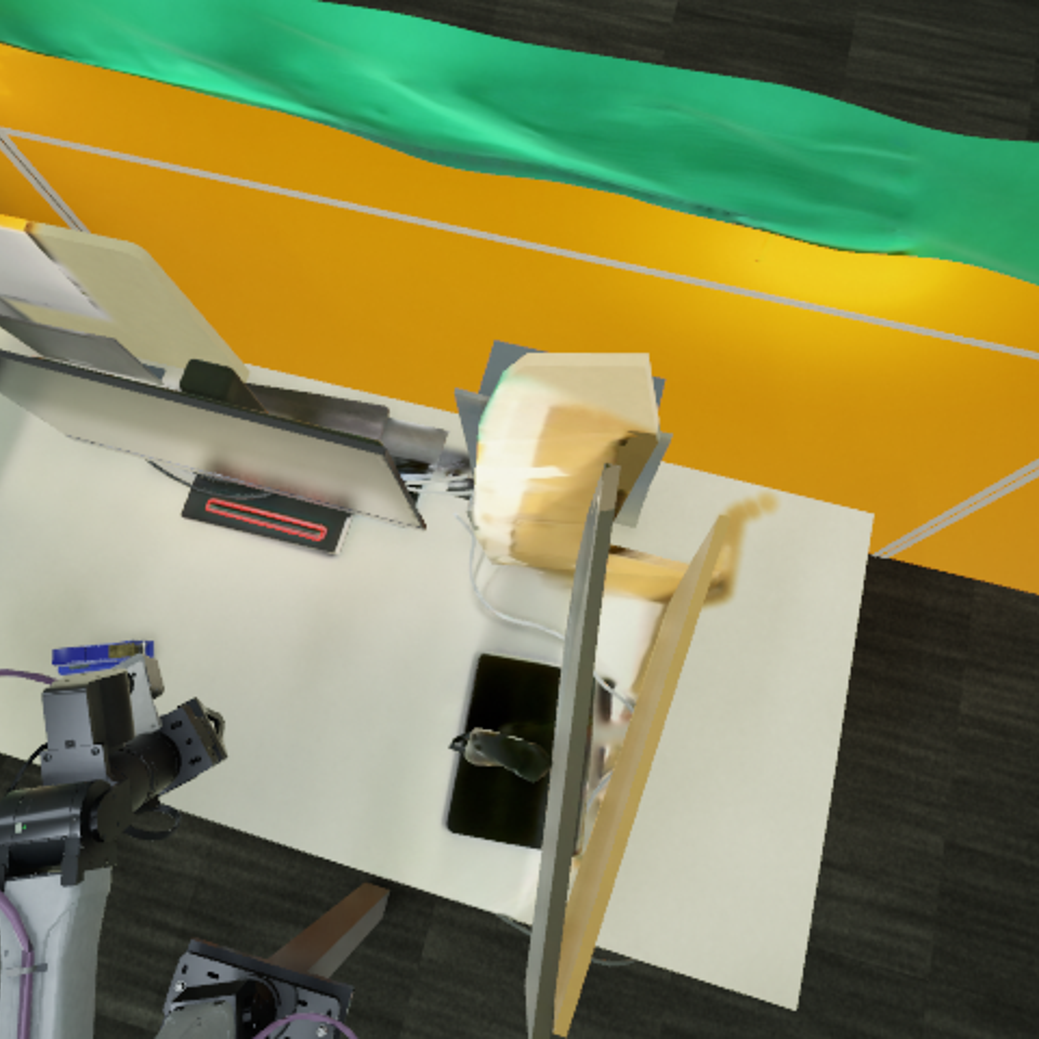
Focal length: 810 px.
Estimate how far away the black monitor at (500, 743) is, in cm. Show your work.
Actual size ≈ 17.9 cm
Edges: (452, 739), (590, 753)
Apparent size = √((590 − 452)² + (753 − 739)²) = 139 px
Distance = focal length × actual size ÷ apparent size = 810 × 17.9 ÷ 139 = 104.3 cm
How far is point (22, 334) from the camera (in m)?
1.14
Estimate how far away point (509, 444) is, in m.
0.78
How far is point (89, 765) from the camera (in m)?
0.64
